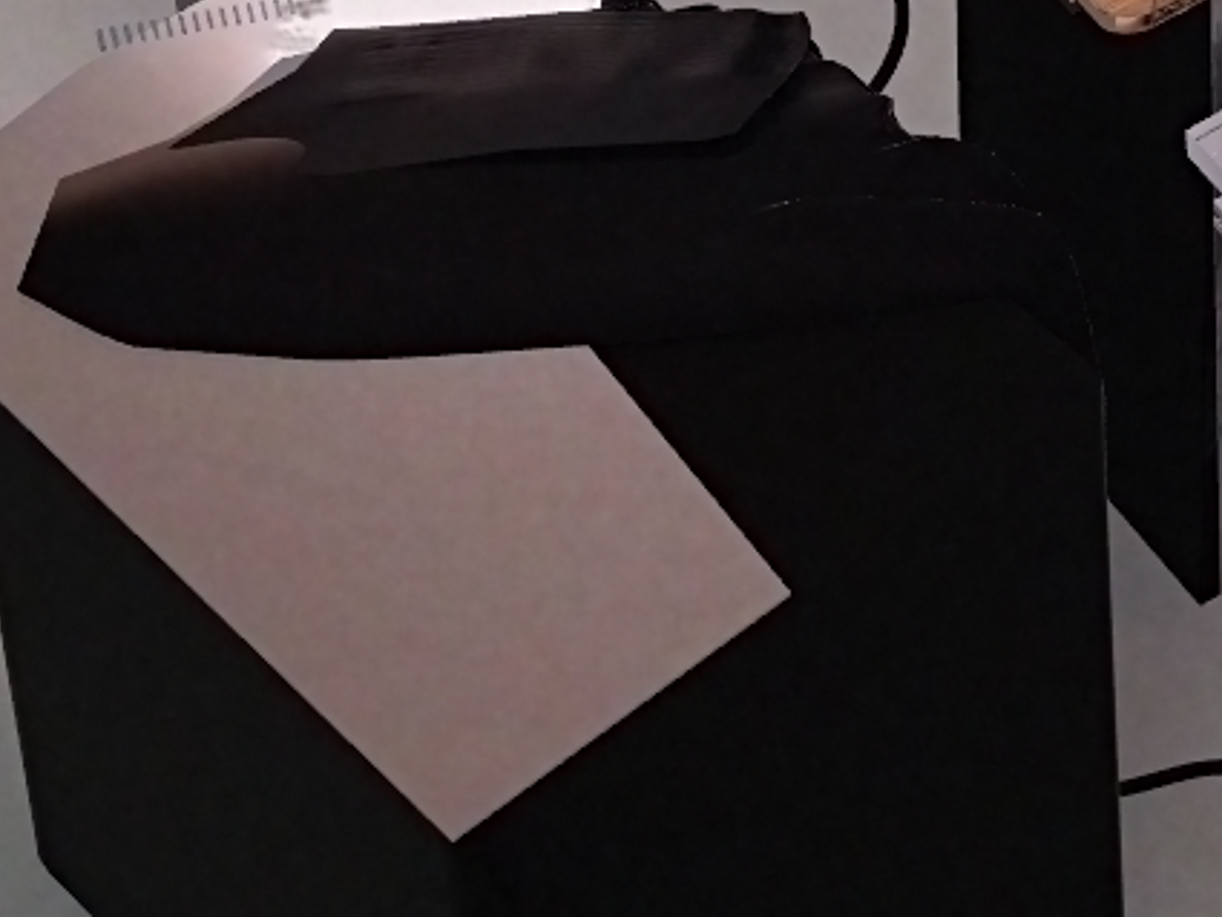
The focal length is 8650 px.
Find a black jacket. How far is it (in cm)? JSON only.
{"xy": [717, 211], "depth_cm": 429.1}
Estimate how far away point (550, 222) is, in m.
4.290
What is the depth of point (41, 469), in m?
4.310
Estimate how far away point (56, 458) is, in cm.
428.1
